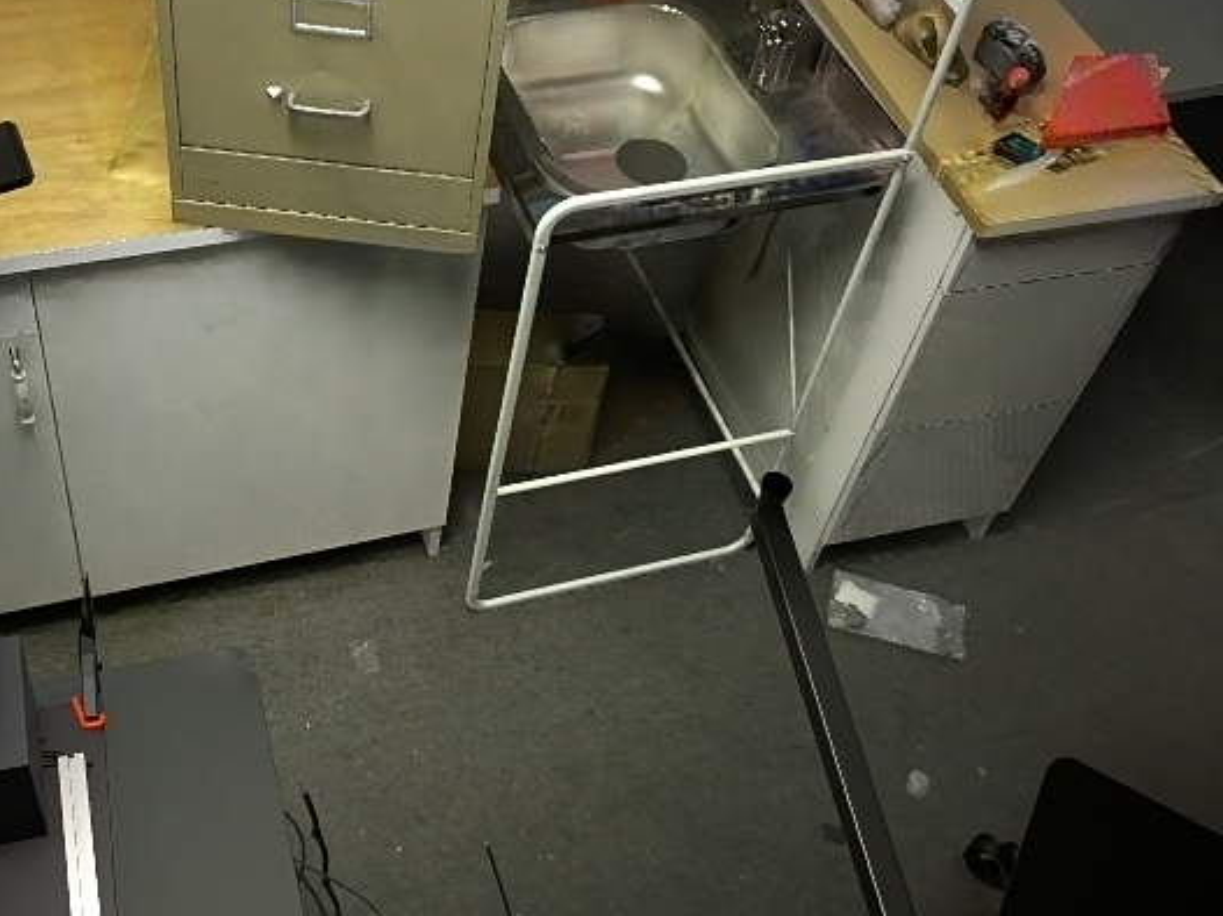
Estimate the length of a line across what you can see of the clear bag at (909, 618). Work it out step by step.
Physical size ≈ 24.0 cm
Edge pixels: (830, 597), (962, 632)
Apparent size = √((962 - 830)² + (632 - 597)²) = 137 px
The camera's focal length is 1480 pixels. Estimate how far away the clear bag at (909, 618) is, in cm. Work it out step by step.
Distance from the camera = focal length · physical size / apparent size = 1480 · 24.0 / 137 = 259.3 cm
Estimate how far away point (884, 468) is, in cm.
246.0
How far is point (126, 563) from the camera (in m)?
2.345
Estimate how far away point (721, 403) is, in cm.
293.1
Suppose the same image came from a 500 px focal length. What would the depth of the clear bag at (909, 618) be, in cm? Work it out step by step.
Distance from the camera = focal length · physical size / apparent size = 500 · 24.0 / 137 = 87.6 cm
